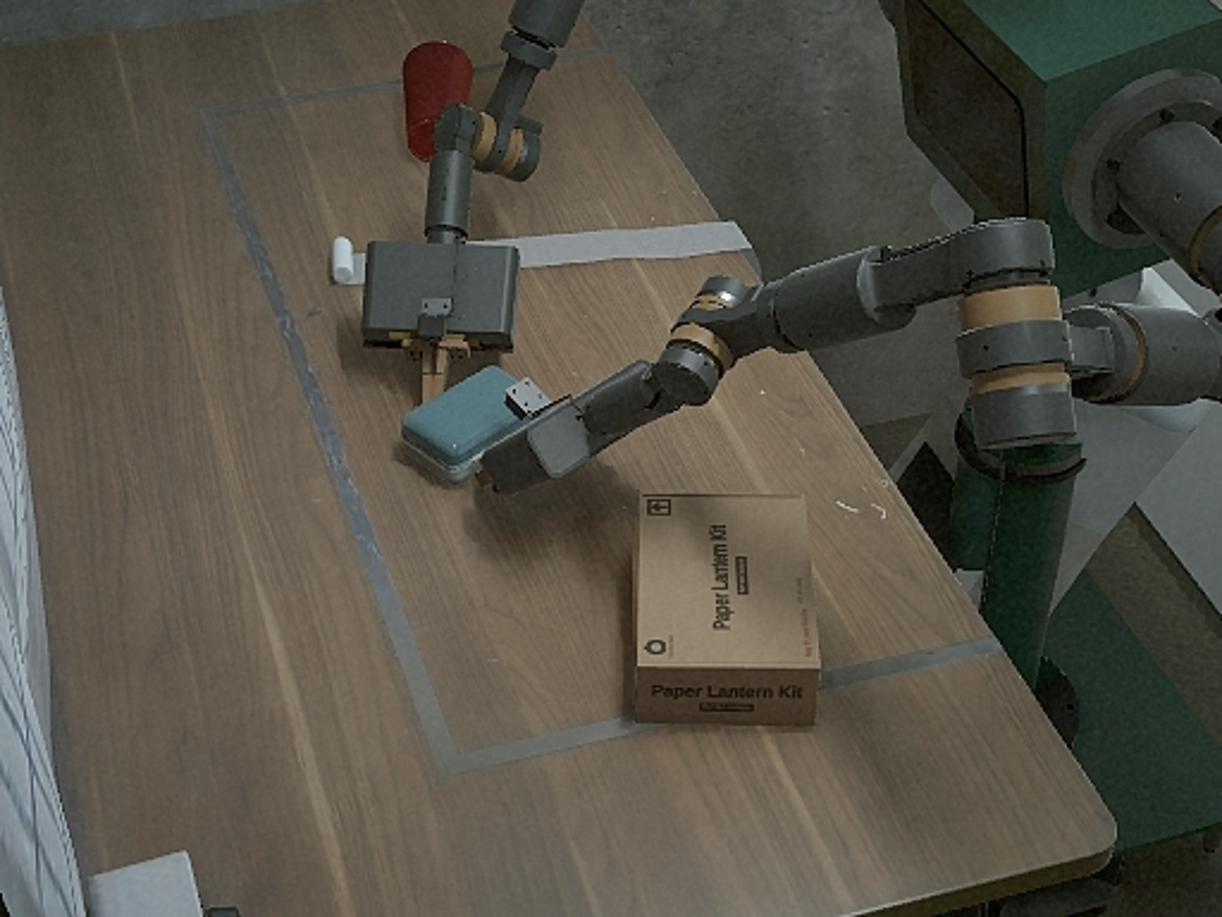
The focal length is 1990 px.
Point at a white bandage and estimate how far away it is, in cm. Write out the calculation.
Position in the image: (559, 249)
Endpoints: (508, 238), (754, 251)
Span in pixels = sqrt((754 - 508)**2 + (251 - 238)**2) = 246 px
Actual span ~ 25.9 cm
Distance from the camera = focal length * actual span / span in pixels = 1990 * 25.9 / 246 = 209.5 cm
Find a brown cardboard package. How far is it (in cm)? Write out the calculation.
Position in the image: (714, 634)
Endpoints: (633, 608), (815, 608)
Span in pixels = 815 - 633 = 182 px
Actual span ~ 14.3 cm
Distance from the camera = focal length * actual span / span in pixels = 1990 * 14.3 / 182 = 156.4 cm
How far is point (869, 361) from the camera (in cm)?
313.5
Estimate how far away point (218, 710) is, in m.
1.558
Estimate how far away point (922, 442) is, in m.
2.322
